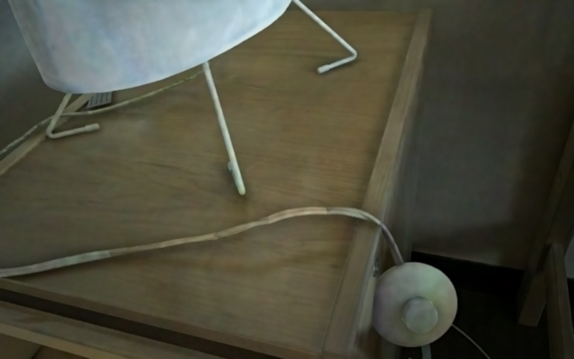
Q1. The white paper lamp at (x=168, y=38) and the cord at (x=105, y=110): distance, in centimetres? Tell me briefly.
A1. ~22.8 cm

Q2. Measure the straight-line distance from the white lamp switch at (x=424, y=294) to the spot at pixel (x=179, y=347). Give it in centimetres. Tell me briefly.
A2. Around 18.6 cm, point to point.

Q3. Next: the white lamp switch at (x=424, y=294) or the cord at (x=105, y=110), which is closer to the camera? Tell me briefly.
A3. The white lamp switch is closest.

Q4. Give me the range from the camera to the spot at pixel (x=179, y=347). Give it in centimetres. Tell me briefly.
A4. About 33.6 cm.

